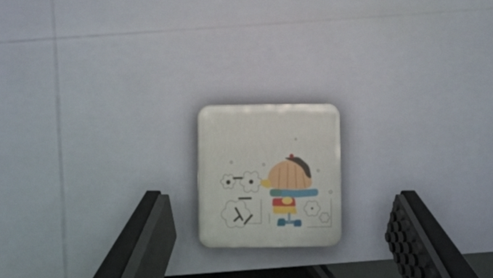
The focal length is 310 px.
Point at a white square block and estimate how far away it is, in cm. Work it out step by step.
Position in the image: (268, 163)
Opposite edges: (197, 176), (341, 176)
Size in the image = 341 − 197 = 144 px
Physical size ≈ 5.7 cm
Depth = focal length × physical size / size in the image = 310 × 5.7 / 144 = 12.3 cm
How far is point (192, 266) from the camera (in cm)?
12.7
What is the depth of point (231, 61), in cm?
12.8
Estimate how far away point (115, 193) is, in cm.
12.7
